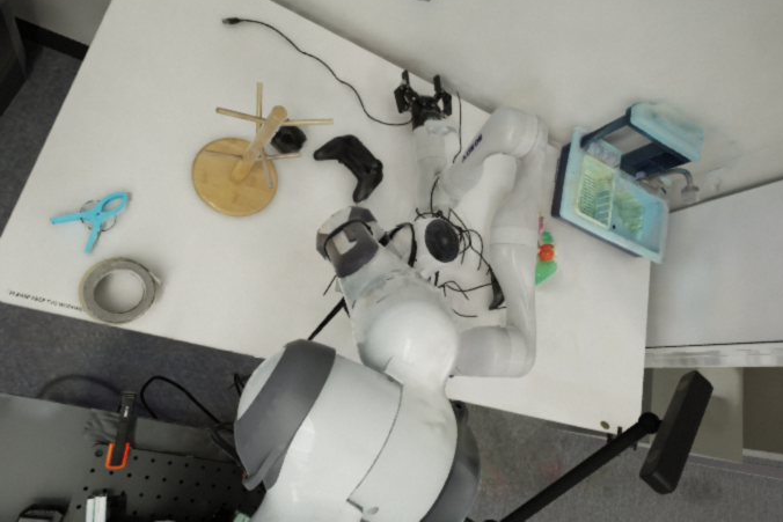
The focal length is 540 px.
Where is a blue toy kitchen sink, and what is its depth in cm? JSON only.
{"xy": [636, 235], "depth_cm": 166.7}
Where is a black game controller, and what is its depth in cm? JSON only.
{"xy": [367, 169], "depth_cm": 119.6}
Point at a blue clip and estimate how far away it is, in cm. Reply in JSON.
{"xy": [99, 219], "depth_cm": 93.8}
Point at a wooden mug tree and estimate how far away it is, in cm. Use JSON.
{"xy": [251, 176], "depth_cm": 109.7}
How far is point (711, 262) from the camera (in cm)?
156.9
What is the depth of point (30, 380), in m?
1.44
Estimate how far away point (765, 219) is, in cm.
145.2
